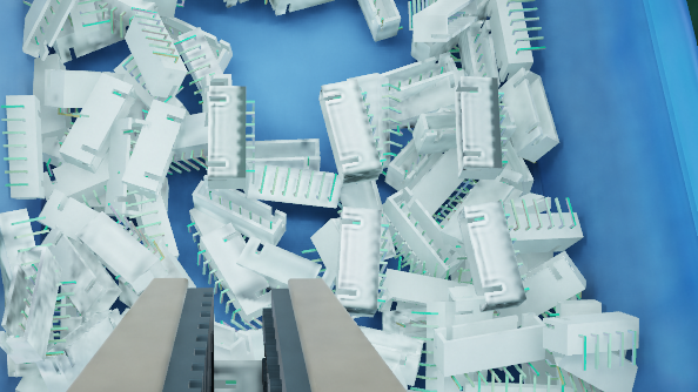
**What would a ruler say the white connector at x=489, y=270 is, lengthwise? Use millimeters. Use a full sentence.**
At full length, the white connector at x=489, y=270 measures close to 21 millimetres.

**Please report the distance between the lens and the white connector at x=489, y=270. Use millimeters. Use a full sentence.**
The z-distance from the camera to the white connector at x=489, y=270 is 166 millimetres.

